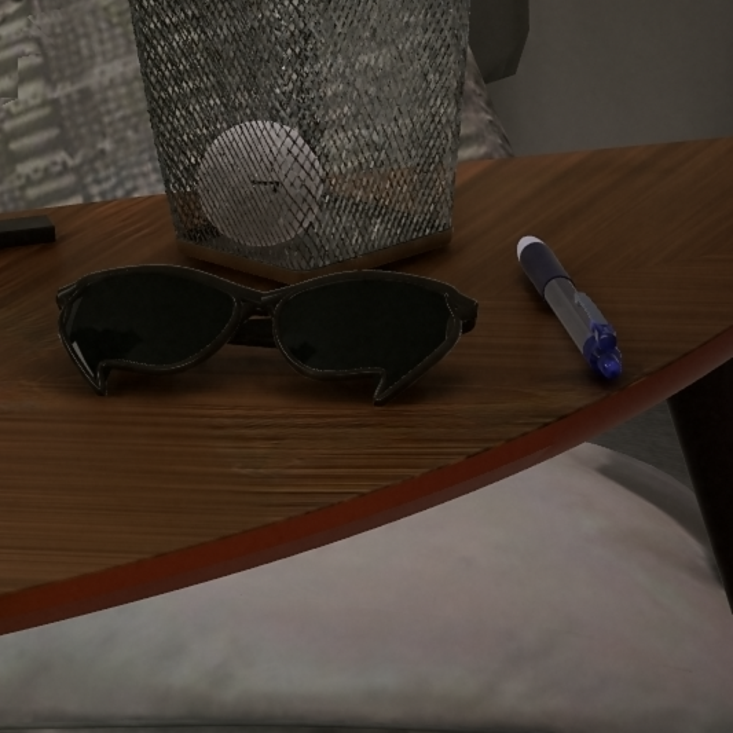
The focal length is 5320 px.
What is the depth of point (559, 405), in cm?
163.0
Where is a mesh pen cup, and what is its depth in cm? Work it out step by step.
Position in the image: (312, 252)
Edges: (148, 112), (462, 112)
Apparent span = 462 − 148 = 314 px
Physical span ≈ 10.5 cm
Distance from the camera = focal length × physical span ÷ apparent span = 5320 × 10.5 ÷ 314 = 177.9 cm
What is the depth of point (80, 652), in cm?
221.1
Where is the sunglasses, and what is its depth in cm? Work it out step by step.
Position in the image: (333, 312)
Edges: (57, 325), (457, 341)
Apparent span = √((457 − 57)² + (341 − 325)²) = 400 px
Physical span ≈ 13.1 cm
Distance from the camera = focal length × physical span ÷ apparent span = 5320 × 13.1 ÷ 400 = 174.2 cm
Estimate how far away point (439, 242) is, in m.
1.795
